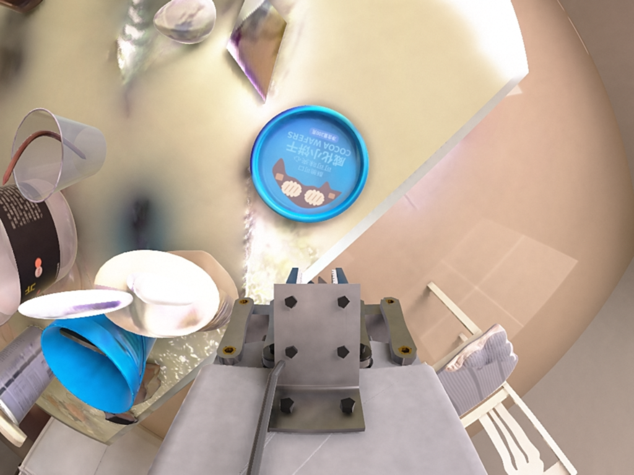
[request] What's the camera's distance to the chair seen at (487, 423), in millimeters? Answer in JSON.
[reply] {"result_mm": 814}
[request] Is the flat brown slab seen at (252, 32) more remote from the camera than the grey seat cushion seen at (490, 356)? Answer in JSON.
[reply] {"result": false}
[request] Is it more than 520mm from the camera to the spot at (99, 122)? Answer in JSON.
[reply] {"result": false}
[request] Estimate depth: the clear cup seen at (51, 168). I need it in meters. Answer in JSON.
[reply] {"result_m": 0.209}
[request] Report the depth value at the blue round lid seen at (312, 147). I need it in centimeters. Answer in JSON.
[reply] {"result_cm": 26.6}
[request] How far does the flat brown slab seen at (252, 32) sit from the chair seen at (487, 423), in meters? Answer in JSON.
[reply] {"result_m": 1.342}
